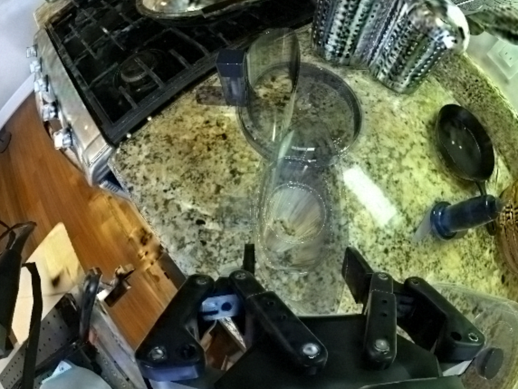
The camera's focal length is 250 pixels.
> Before approaching the small black skillet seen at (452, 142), how far must I move horizontally and vertically to be lined up (cm)? Round it. Just the number. Positive means right and up.
34, 10
> Determine the vertical component, in the gripper camera image, of the clear plastic kitchenware seen at (265, 62)'s offset from the gripper's pointing line. (Unit: cm) Round it. Just the number. Count up as positive.
19
> Calculate the tool-frame translation, excluding approach, that aligns the gripper with the stove grate seen at (155, 102). (Unit: cm) Round it. Just the number. Use signs: + is right and up.
-20, 14
> Depth of the small black skillet from the viewer (cm)? Round it. Just the number.
35
> distance gripper fingertips→the silver utensil holder seen at (328, 19) (cm)? Round it. Just the number.
39
> how much left or right till im lined up with the clear plastic kitchenware seen at (265, 62)
(Unit: cm) Round it. Just the number. Positive means right.
-2
